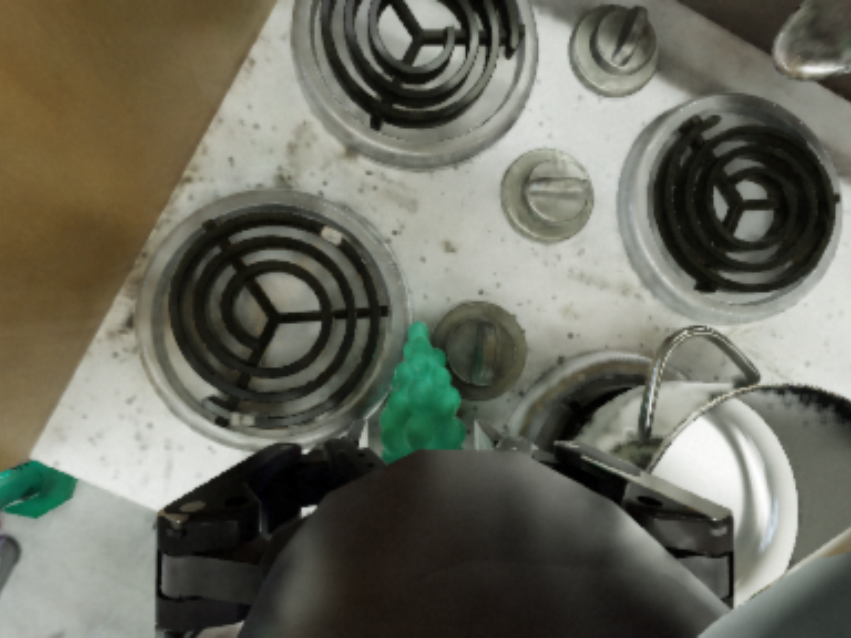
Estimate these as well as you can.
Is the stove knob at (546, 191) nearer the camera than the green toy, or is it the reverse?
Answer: Closer: the green toy
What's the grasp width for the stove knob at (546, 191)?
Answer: Probably around 36 mm.
